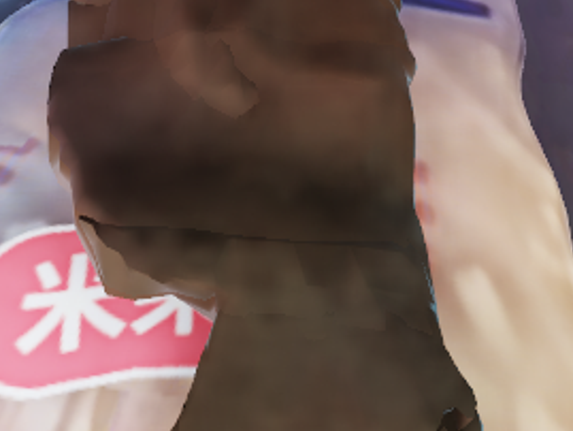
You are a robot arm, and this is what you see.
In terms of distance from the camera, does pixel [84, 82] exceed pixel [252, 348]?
yes

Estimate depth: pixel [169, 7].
roughly 15.3 centimeters

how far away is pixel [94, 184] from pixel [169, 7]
roughly 5.6 centimeters

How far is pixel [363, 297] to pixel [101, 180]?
roughly 5.6 centimeters

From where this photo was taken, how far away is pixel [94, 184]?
roughly 12.3 centimeters

